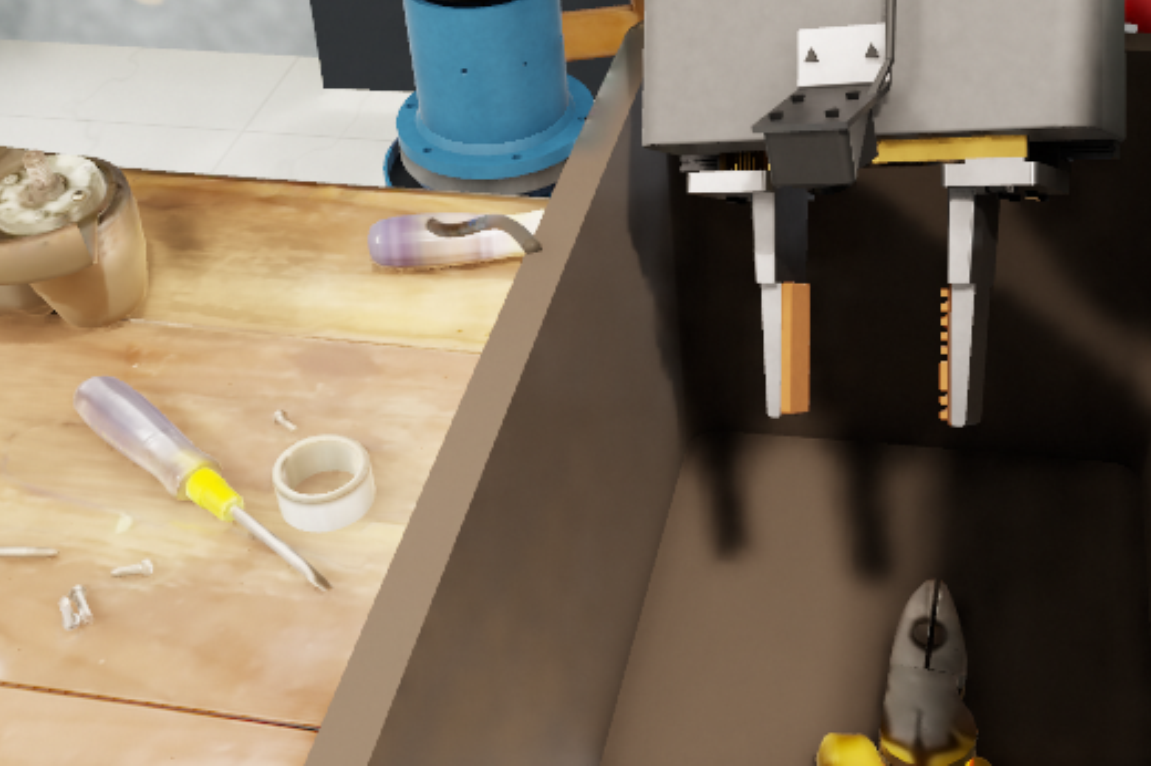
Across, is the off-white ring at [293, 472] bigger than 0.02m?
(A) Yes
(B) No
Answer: A
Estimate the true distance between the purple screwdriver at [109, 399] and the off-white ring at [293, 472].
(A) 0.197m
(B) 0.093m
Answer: B
